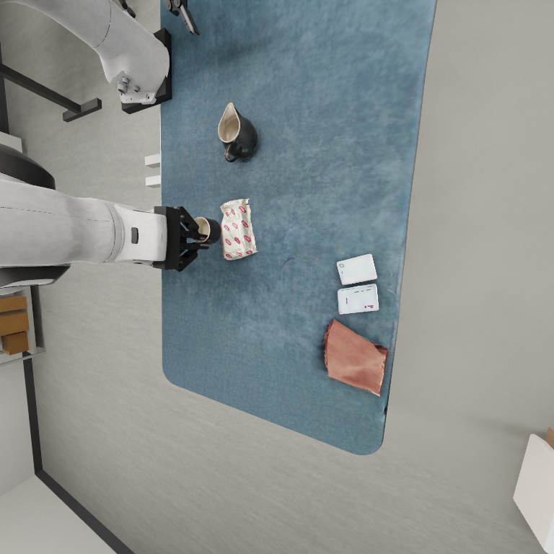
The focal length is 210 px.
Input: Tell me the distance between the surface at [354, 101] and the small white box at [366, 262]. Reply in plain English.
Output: They're about 335 mm apart.
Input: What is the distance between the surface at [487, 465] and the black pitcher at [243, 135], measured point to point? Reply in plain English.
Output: I'd say 1720 mm.
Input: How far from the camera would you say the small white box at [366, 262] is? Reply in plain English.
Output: Depth: 427 mm.
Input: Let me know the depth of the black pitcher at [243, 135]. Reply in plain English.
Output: The black pitcher at [243, 135] sits about 476 mm away.
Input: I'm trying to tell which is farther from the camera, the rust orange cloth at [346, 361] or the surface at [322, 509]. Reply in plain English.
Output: It's the surface at [322, 509].
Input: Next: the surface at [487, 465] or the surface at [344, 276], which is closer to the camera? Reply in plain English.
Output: Should be the surface at [344, 276].
